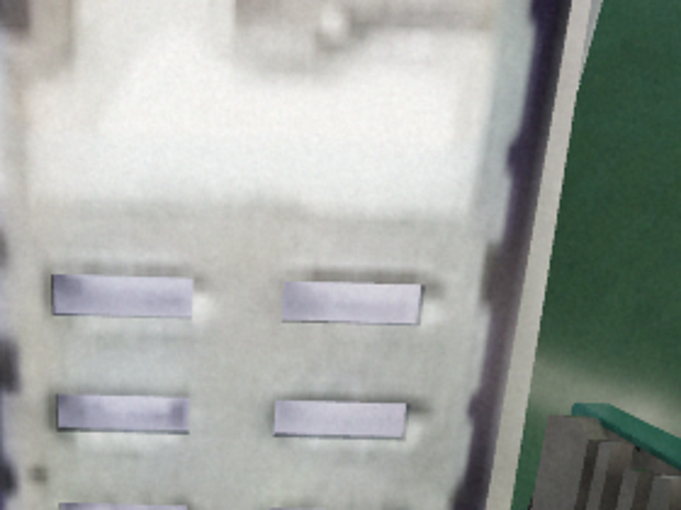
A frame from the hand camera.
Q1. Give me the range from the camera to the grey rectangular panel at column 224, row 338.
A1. 3.5 inches

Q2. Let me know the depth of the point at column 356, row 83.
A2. 3.5 inches

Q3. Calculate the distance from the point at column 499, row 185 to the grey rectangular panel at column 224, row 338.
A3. 1.6 inches

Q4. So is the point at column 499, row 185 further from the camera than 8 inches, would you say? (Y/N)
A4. N

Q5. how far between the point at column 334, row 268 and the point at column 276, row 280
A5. 0.3 inches

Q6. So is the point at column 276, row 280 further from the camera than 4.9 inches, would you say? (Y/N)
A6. N

